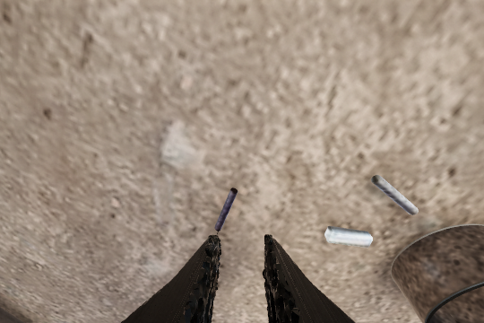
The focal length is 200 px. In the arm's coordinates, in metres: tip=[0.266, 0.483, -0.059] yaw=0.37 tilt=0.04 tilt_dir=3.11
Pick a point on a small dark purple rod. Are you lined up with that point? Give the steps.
Small dark purple rod: at (229, 200)
Where the gripper would land: (243, 220)
Error right in the image: about -0.006 m
Error up in the image: about 0.016 m
Image right, in the arm's axes = (cos(yaw), sin(yaw)) = (cos(0.37), sin(0.37)) = (0.932, 0.362)
Image up, in the arm's axes = (-sin(yaw), cos(yaw)) = (-0.362, 0.932)
Move = error right * image right + error up * image up = -0.006 * (0.932, 0.362) + 0.016 * (-0.362, 0.932) = (-0.011, 0.013) m
Target = tip + move = (0.266, 0.483) + (-0.011, 0.013) = (0.255, 0.496) m
Length of the move = sqrt((-0.011)^2 + 0.013^2) = 0.017 m
Lined up (within 0.02 m)? 0.017 < 0.02, so yes
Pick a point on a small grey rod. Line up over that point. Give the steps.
Small grey rod: at (404, 205)
Where the gripper would land: (243, 220)
Error right in the image: about 0.078 m
Error up in the image: about 0.018 m
Image right, in the arm's axes = (cos(yaw), sin(yaw)) = (cos(0.37), sin(0.37)) = (0.932, 0.362)
Image up, in the arm's axes = (-sin(yaw), cos(yaw)) = (-0.362, 0.932)
Move = error right * image right + error up * image up = 0.078 * (0.932, 0.362) + 0.018 * (-0.362, 0.932) = (0.066, 0.045) m
Target = tip + move = (0.266, 0.483) + (0.066, 0.045) = (0.332, 0.528) m
Length of the move = sqrt(0.066^2 + 0.045^2) = 0.080 m
Lined up before moving (within 0.02 m)? 0.080 >= 0.02, so no
